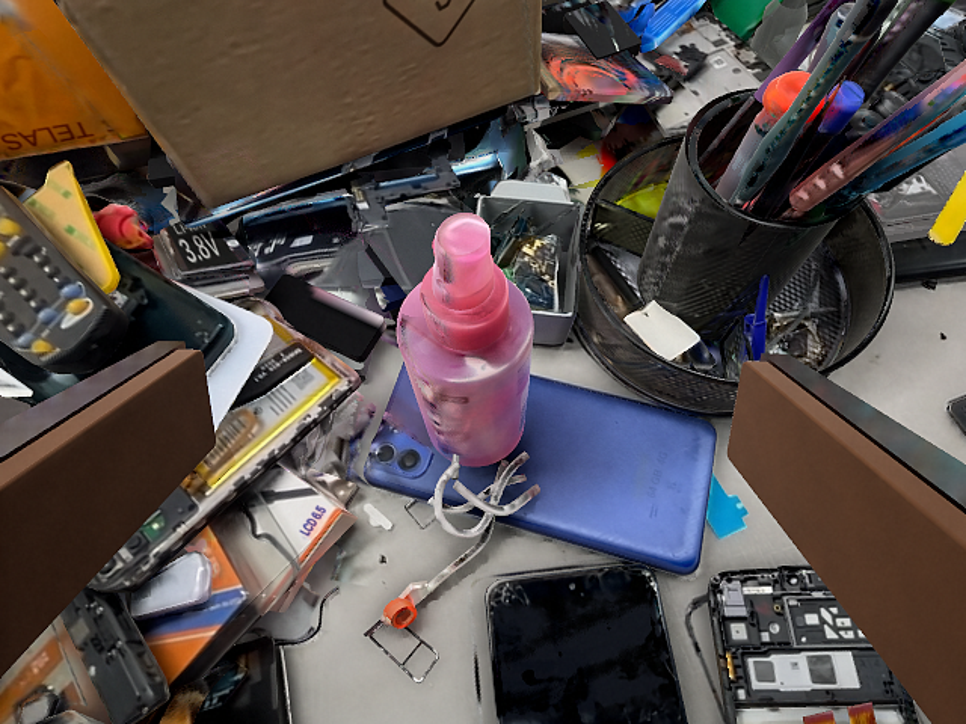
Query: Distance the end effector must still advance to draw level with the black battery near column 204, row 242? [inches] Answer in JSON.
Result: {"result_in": 8.7}
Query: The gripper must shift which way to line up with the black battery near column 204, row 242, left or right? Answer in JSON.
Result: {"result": "left"}
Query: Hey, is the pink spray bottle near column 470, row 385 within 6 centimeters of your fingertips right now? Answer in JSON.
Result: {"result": false}
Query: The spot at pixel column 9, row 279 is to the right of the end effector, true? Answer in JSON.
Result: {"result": false}
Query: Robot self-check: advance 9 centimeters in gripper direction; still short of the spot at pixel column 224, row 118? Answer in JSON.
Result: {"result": true}
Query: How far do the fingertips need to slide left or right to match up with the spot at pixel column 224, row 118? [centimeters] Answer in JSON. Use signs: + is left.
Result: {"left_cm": 11.0}
